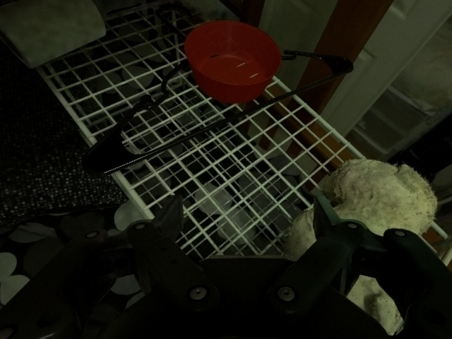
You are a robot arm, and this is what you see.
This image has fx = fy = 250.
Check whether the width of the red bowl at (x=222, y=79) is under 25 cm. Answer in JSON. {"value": true}
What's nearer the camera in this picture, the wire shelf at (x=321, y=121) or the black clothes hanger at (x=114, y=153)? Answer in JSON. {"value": "black clothes hanger"}
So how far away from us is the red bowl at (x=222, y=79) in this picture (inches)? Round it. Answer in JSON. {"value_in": 14}
